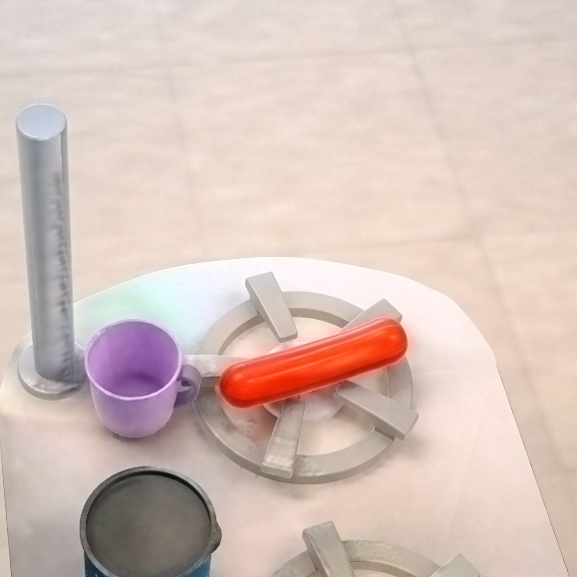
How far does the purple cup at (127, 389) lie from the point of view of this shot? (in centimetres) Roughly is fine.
79 centimetres
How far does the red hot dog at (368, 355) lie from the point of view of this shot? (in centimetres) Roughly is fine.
77 centimetres
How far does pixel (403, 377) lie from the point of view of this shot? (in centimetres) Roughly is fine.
80 centimetres
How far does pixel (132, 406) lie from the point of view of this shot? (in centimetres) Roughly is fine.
73 centimetres
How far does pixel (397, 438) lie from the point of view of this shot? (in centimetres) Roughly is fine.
78 centimetres
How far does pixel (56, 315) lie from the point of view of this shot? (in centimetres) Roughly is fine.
73 centimetres
